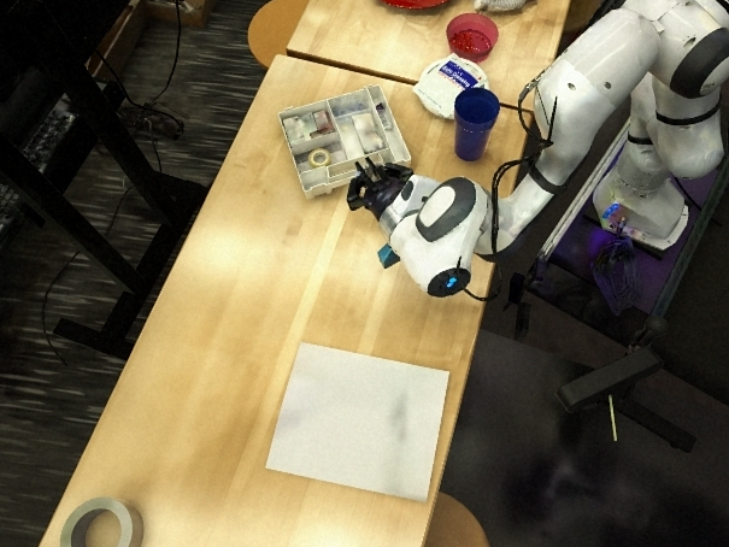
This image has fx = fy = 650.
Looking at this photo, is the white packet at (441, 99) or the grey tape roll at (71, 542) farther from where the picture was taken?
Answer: the white packet
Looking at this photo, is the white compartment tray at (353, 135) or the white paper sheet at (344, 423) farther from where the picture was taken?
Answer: the white compartment tray
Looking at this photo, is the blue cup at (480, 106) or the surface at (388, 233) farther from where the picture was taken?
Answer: the blue cup at (480, 106)
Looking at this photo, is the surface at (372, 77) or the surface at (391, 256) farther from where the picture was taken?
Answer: the surface at (372, 77)
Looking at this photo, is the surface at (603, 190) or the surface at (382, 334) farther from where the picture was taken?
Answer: the surface at (603, 190)
